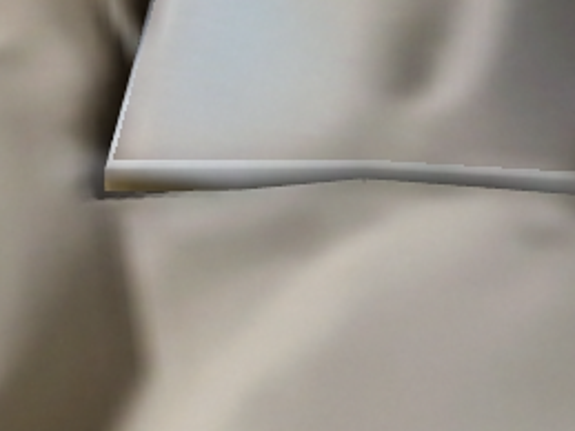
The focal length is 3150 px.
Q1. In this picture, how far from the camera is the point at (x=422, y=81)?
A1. 479 mm.

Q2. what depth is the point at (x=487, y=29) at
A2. 488 mm.

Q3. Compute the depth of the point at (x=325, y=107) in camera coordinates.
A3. 474 mm.

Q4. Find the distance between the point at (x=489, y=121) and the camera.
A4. 471 mm.

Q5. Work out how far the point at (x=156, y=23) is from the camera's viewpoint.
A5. 486 mm.

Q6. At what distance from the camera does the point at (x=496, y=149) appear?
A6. 466 mm.

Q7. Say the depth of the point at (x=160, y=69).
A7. 478 mm.

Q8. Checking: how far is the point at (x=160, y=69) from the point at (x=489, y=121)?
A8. 51 mm.

